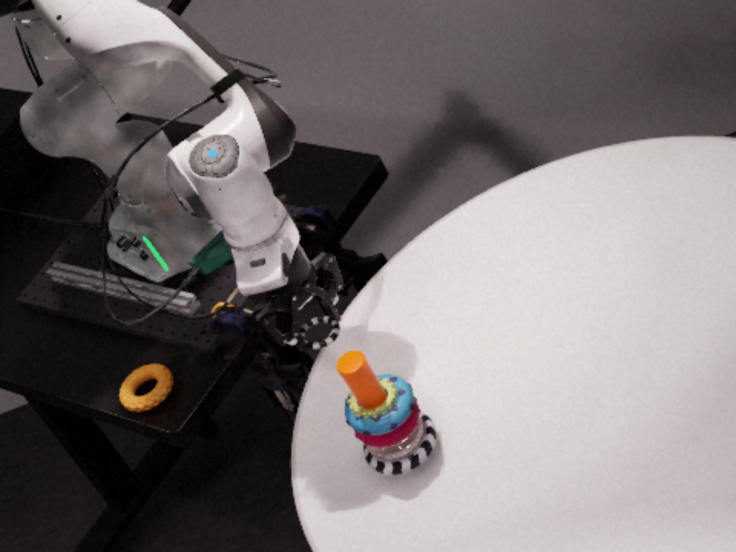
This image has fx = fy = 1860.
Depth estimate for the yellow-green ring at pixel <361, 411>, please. 2.46 m
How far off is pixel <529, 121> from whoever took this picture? 4.28 m
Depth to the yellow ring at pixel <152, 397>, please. 2.82 m
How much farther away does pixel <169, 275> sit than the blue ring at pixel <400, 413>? 0.50 m
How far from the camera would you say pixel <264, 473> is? 4.18 m
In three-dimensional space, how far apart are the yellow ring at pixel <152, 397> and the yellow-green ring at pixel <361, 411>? 0.48 m
